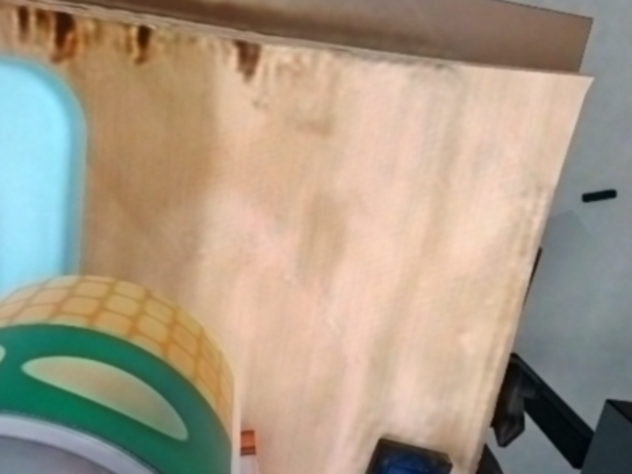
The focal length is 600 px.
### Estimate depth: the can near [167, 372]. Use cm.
9.6 cm

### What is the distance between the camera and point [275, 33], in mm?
233 mm

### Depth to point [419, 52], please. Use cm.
24.2 cm

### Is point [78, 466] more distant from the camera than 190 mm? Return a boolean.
false

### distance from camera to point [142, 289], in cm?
11.8 cm

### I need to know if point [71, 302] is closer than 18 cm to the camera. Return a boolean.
true

